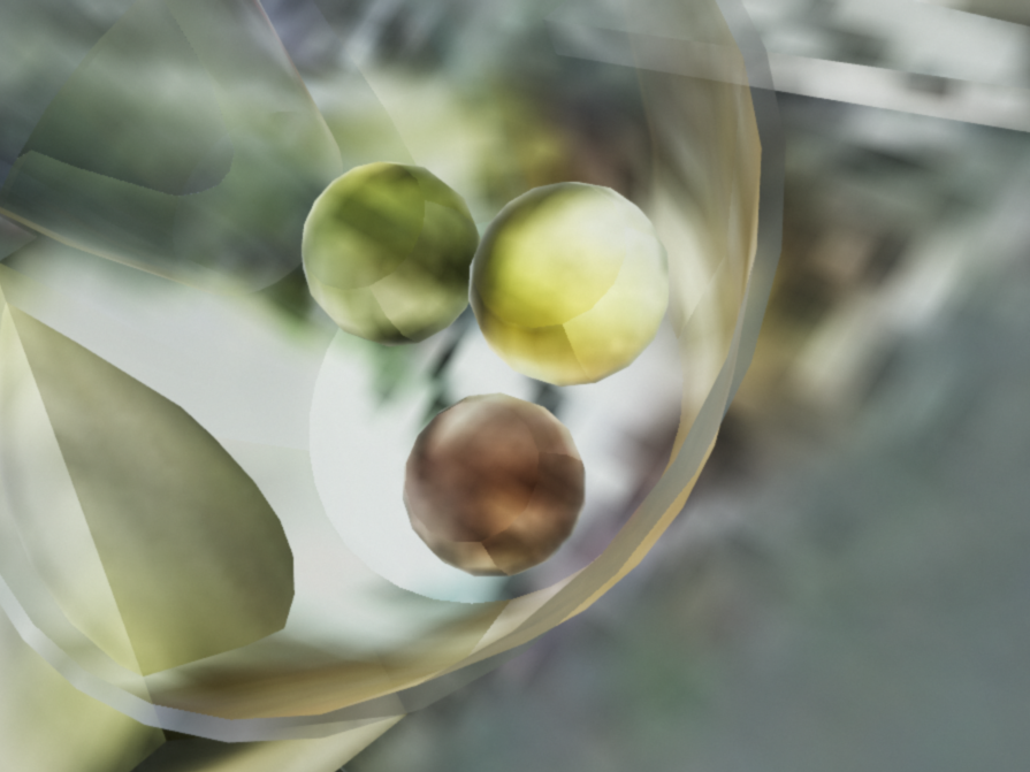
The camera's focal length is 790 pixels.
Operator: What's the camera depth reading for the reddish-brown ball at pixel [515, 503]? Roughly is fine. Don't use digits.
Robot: Fourteen centimetres.
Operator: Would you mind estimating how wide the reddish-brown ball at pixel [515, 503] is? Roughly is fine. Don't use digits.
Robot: Three centimetres.
